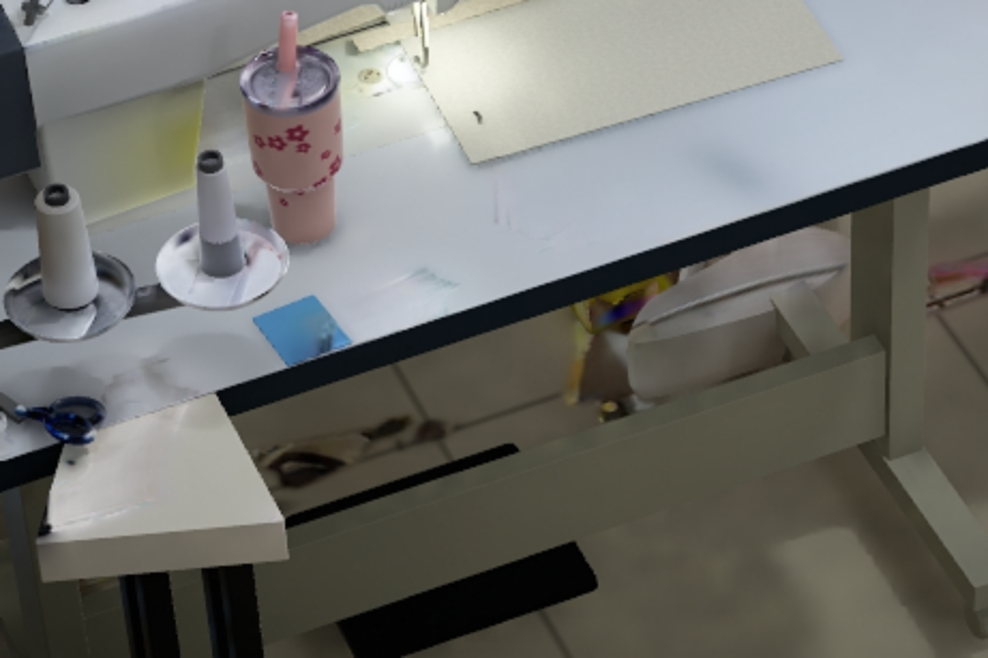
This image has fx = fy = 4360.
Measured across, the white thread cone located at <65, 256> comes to 0.05 meters.
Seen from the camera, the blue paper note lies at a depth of 4.06 meters.
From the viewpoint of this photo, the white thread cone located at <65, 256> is 3.87 meters away.
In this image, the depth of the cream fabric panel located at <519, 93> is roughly 4.31 meters.
